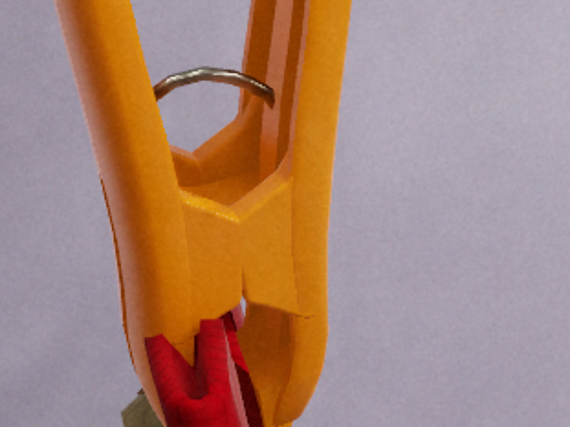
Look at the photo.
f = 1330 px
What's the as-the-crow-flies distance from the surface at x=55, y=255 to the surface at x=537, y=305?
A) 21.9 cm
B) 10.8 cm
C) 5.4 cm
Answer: A)
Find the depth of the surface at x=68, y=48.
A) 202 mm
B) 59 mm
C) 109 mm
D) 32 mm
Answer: C)
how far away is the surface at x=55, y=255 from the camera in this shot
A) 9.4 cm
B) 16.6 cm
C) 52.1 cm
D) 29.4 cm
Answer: C)
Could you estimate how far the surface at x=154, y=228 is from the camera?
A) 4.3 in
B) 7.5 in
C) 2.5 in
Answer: A)
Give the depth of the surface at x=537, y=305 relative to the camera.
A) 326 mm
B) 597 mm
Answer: B)
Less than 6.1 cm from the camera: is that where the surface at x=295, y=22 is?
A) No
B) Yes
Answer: A)
